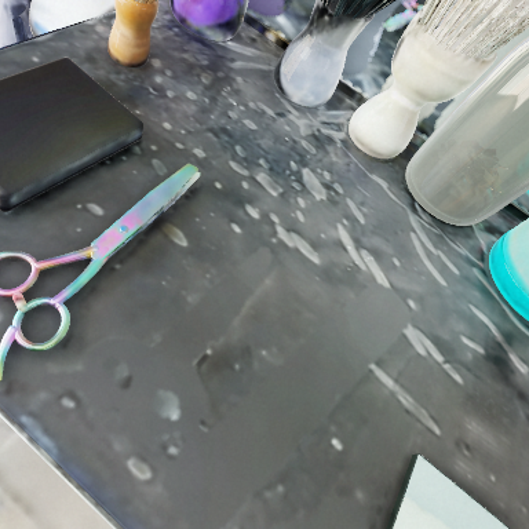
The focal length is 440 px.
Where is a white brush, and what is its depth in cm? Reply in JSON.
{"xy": [438, 33], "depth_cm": 27.7}
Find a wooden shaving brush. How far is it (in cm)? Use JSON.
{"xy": [128, 33], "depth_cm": 31.0}
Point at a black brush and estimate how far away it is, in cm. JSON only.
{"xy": [321, 44], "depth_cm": 33.4}
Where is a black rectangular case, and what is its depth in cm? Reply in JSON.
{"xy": [26, 123], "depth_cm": 25.3}
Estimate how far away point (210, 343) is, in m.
0.230
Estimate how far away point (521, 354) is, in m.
0.292
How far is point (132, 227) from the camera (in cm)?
24.8
